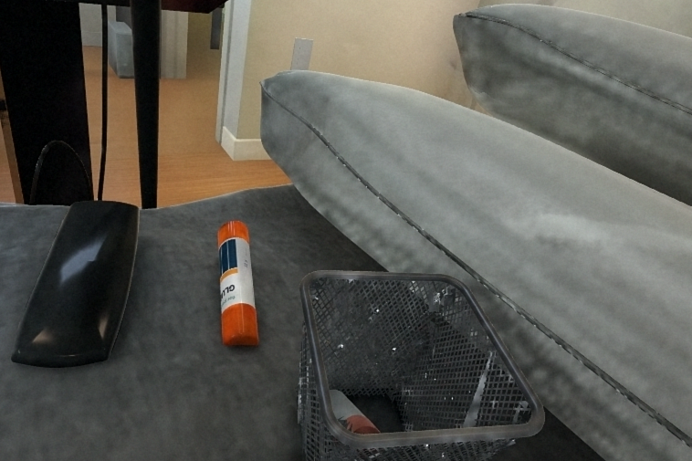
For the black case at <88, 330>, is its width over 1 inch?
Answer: Yep
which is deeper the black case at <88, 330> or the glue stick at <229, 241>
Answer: Of the pair the black case at <88, 330> and the glue stick at <229, 241>, the one farther out is the glue stick.
